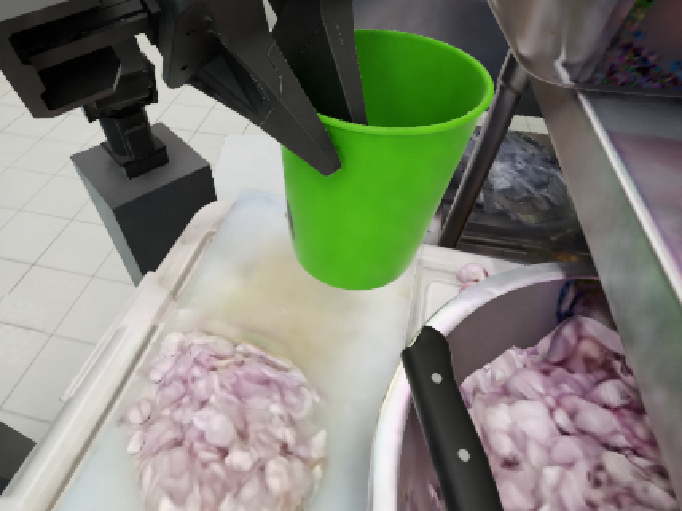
> Give me the depth of the green container located at <388, 167>. Give it in mm.
163 millimeters.
> Taking depth into account, what's the distance between the point at <418, 183> and the green container located at <388, 167> (mm)?
19 millimeters.
> What is the distance between the camera and the point at <203, 222> (mm)?
443 millimeters.
> I want to know how far the point at <150, 166> is from the camera. Give it in mm.
493 millimeters.
> Does the point at <244, 226> appear closer to the camera than the point at <376, 400> in this picture? Yes or no?
No.
> Determine the distance from the point at <376, 400> to the point at <203, 222>. Give it in mm.
272 millimeters.
> I want to know how far the point at <150, 166> is from the point at <244, 226>. Give it in mm.
180 millimeters.
> At what distance from the camera does the point at <458, 507> appear (mm)?
170 millimeters.
